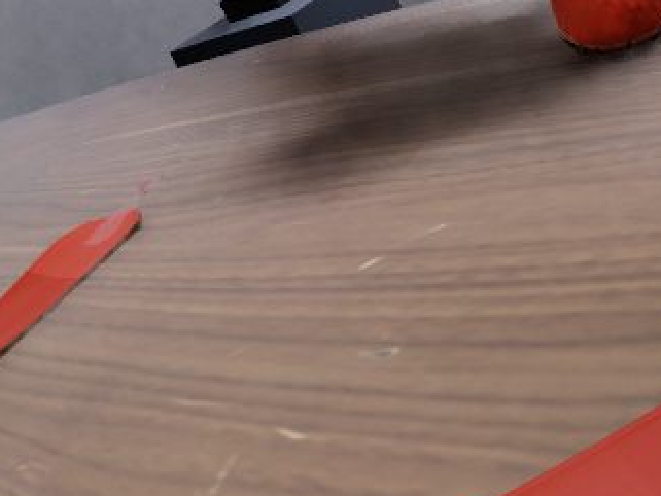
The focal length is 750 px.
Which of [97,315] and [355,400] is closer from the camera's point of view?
[355,400]

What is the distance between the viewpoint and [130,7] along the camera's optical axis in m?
1.073

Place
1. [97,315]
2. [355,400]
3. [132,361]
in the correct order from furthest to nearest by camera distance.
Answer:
[97,315]
[132,361]
[355,400]

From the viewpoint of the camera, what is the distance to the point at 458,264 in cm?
16.1

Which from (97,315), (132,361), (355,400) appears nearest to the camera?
(355,400)

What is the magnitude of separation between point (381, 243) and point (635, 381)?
83 mm

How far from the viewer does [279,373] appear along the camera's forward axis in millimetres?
155

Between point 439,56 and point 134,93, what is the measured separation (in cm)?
27.6

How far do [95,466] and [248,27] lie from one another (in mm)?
446

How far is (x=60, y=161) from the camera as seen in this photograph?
16.40 inches

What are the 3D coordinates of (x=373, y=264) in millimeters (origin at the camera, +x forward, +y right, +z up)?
(176, 10, -4)

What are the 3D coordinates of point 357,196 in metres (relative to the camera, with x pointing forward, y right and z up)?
(0.211, 0.008, 0.014)

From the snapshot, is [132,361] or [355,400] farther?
[132,361]

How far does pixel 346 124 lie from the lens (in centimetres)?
26.5

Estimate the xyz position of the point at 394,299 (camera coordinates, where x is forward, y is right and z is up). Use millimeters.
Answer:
(160, 14, -11)

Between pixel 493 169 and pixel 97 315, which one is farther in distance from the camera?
pixel 97 315

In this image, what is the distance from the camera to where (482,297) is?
147mm

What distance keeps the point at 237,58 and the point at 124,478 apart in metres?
0.344

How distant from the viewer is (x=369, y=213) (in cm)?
19.9

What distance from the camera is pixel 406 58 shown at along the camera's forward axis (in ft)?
0.997

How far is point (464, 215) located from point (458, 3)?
209mm

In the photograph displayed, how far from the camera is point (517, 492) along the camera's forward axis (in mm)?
102
